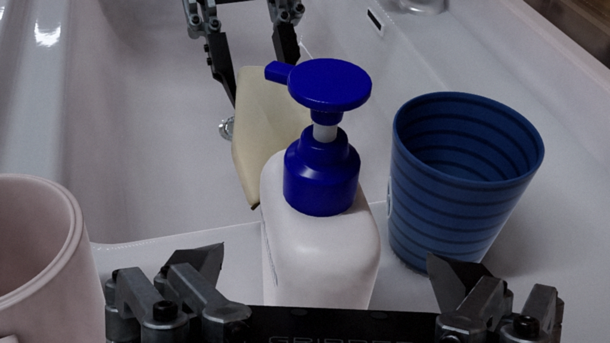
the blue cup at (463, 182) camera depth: 27.8 centimetres
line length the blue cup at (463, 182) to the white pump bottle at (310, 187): 10.3 centimetres
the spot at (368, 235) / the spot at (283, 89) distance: 20.3 centimetres
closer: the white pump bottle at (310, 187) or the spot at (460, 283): The spot at (460, 283)
